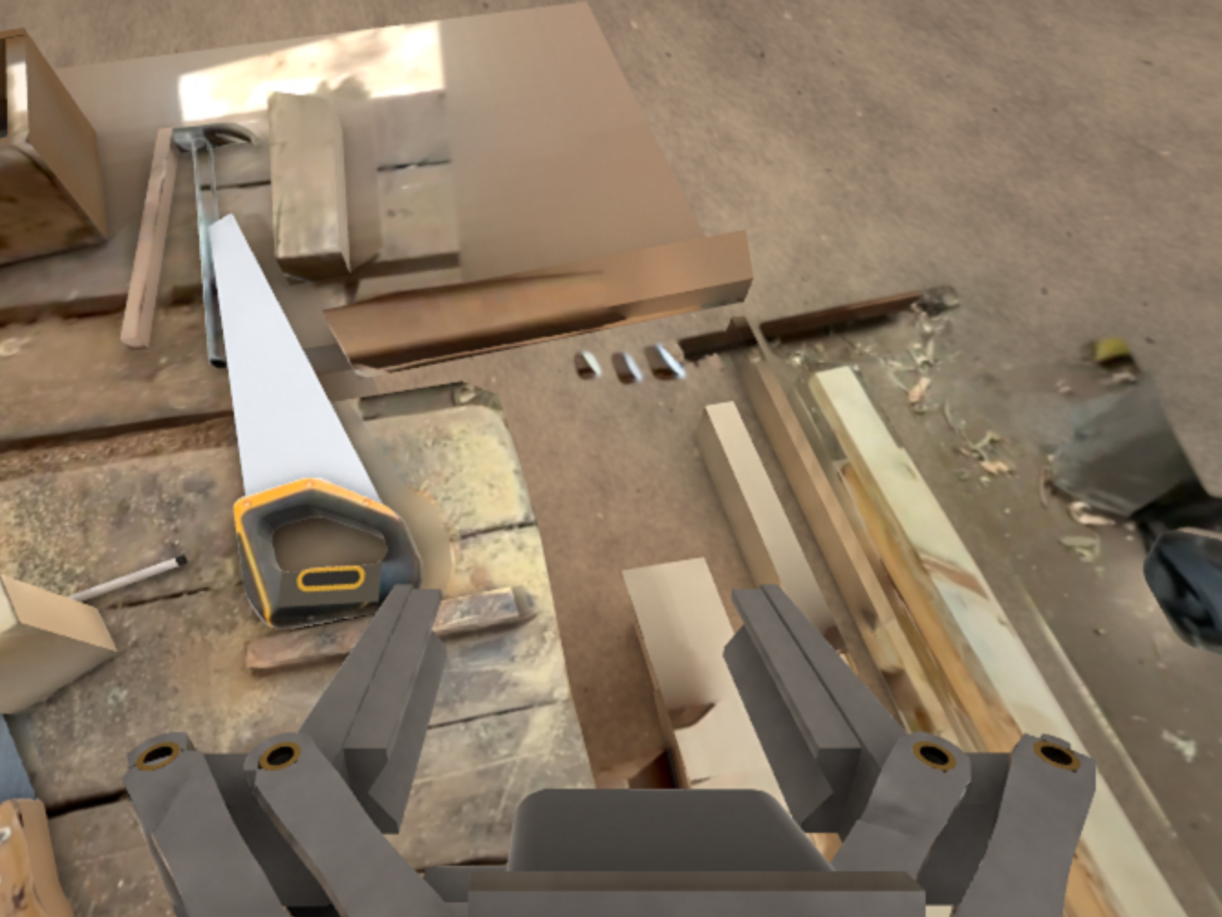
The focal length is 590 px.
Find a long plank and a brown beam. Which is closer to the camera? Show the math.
Long plank: at (930, 712), depth ≈ 126.7 cm
Brown beam: at (370, 330), depth ≈ 61.8 cm
Comparison: 61.8 < 126.7
Closer: brown beam
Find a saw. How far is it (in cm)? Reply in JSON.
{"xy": [278, 469], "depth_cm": 53.8}
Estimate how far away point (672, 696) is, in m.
1.075
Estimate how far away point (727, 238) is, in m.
0.675
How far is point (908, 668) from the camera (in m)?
1.304
